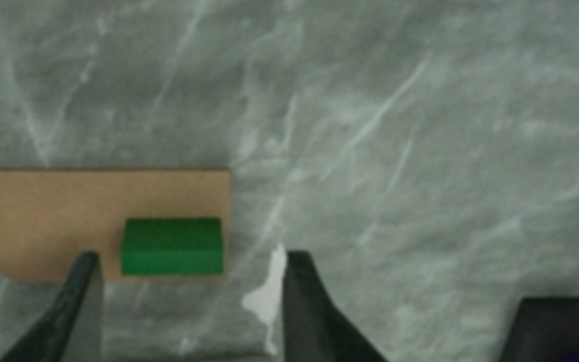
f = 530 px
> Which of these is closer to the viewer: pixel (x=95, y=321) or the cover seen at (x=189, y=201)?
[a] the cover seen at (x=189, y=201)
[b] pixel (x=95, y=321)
[b]
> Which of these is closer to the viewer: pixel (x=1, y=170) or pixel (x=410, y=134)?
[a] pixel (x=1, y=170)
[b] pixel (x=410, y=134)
[a]
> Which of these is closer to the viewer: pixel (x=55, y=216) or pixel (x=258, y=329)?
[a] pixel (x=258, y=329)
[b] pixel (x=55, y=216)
[b]
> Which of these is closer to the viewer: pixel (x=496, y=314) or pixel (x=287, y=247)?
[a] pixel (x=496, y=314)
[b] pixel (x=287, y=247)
[b]
